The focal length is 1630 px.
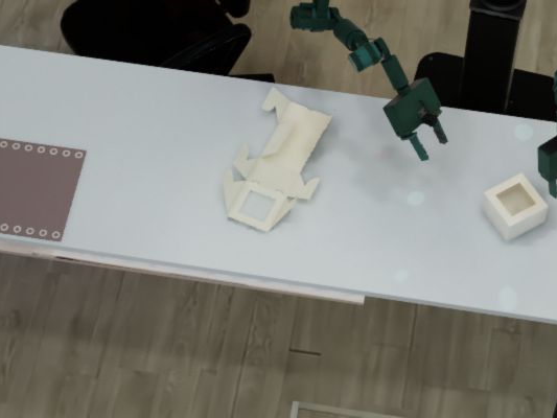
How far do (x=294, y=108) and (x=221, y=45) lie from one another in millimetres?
663

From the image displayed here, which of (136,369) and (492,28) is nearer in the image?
(492,28)

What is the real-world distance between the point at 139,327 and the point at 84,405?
1.011 ft

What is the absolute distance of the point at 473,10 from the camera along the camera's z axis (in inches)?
176.80

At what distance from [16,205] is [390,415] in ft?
4.371

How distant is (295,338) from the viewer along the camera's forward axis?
5.082 meters

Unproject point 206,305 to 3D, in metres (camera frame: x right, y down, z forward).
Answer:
(-0.227, 0.304, 5.147)

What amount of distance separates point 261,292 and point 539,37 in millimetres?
1383

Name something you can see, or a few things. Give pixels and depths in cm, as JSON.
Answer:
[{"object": "cream window box", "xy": [519, 206], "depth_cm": 426.2}, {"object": "reddish-brown place mat", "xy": [16, 195], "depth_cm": 439.6}, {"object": "unfolded cream box", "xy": [287, 166], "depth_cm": 442.6}]

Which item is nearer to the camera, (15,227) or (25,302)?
(15,227)

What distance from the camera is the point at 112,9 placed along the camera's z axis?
5.169m

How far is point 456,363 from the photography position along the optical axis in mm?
5028

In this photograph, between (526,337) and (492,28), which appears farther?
(526,337)

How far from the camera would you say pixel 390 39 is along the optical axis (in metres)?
5.674

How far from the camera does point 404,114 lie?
13.613ft

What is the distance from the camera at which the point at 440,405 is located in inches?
195.07

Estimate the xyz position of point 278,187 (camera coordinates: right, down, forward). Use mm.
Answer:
(0, -58, 4394)

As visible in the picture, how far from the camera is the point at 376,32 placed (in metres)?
5.689
